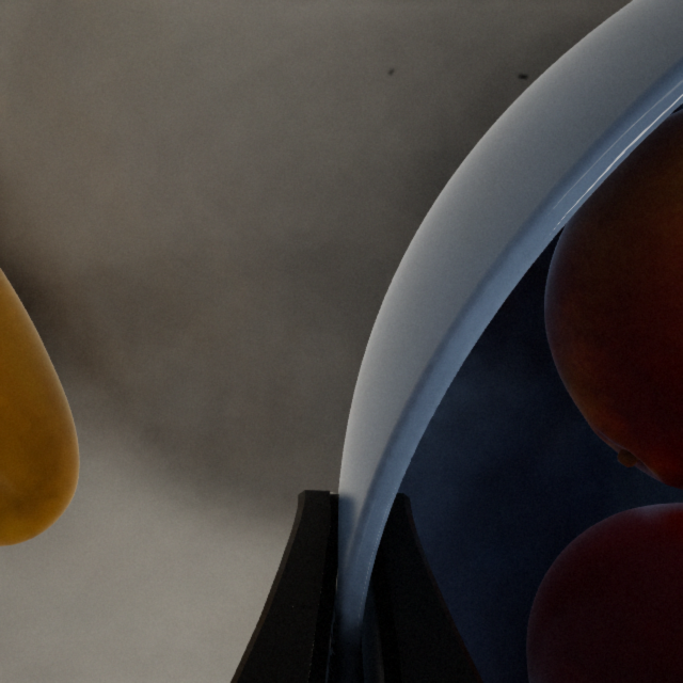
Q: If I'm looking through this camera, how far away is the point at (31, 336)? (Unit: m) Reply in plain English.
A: Somewhere near 0.150 m.
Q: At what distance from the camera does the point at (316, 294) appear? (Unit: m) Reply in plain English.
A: Roughly 0.188 m.
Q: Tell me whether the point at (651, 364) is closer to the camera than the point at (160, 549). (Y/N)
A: Y
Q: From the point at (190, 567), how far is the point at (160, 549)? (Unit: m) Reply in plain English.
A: That's roughly 0.011 m.
